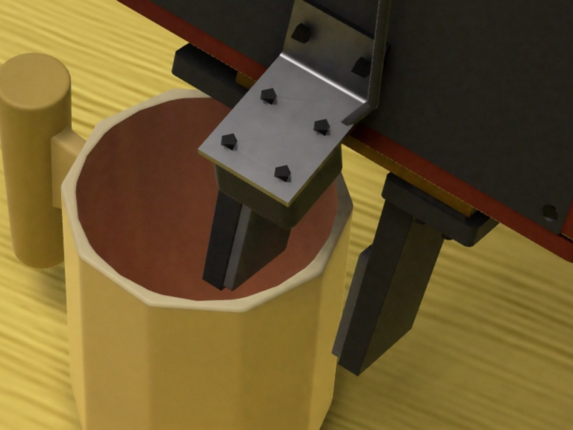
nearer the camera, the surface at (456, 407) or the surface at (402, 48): The surface at (402, 48)
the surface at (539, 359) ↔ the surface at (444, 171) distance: 7.4 inches
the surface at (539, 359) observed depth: 28.6 inches
